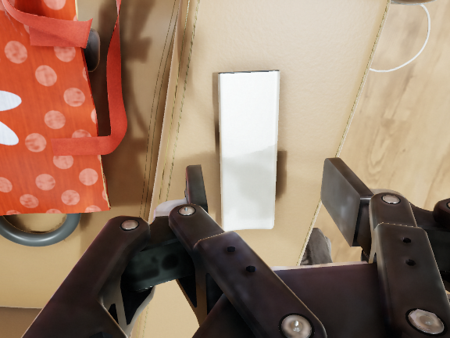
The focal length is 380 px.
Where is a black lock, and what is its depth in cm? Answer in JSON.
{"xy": [22, 235], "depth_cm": 48.4}
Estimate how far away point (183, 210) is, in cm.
12.2
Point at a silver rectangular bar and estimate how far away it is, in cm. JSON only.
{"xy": [251, 162], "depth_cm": 20.4}
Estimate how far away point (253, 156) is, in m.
0.203
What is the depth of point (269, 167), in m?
0.205
